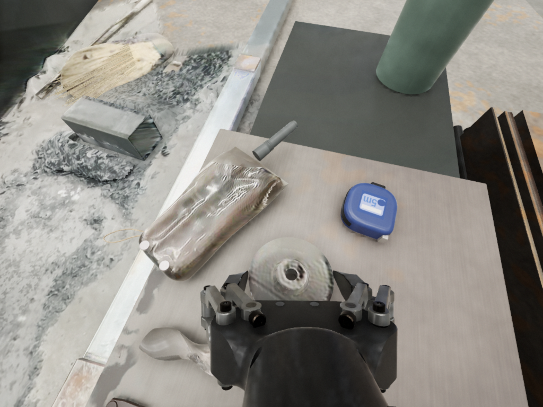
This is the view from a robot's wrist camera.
Question: Depth-wise, which is further back, the straw broom at (114, 68) or the surface at (368, 363)?
1: the straw broom at (114, 68)
2: the surface at (368, 363)
Answer: 1: the straw broom at (114, 68)

Question: How much farther off is the grey metal block at (99, 130) than the surface at (313, 336)?
1: 45.7 centimetres
2: 92.9 centimetres
Answer: 1: 45.7 centimetres

Question: Estimate depth: the surface at (240, 161).
1: 50.7 centimetres
2: 26.2 centimetres
3: 98.2 centimetres
Answer: 2: 26.2 centimetres

Question: Distance between the straw broom at (114, 68) and the blue tape measure at (376, 220) please
1: 86.6 centimetres
2: 283.6 centimetres
3: 513.1 centimetres
4: 156.8 centimetres
Answer: 1: 86.6 centimetres

Question: Check which of the surface at (375, 237) and the surface at (94, 40) is farther from the camera.
1: the surface at (375, 237)
2: the surface at (94, 40)
Answer: 2: the surface at (94, 40)

Question: is the surface at (228, 360) behind the blue tape measure at (376, 220) depth-wise
1: No
2: Yes
Answer: 1: No

Question: how far between the surface at (104, 107) and the grey metal block at (99, 130)
1: 2.0 centimetres
2: 3.8 centimetres
3: 7.2 centimetres
Answer: 3: 7.2 centimetres

Question: I want to know how far the surface at (313, 336) is from the surface at (228, 360).
1: 2.9 centimetres
2: 1.9 centimetres
3: 4.5 centimetres
Answer: 3: 4.5 centimetres

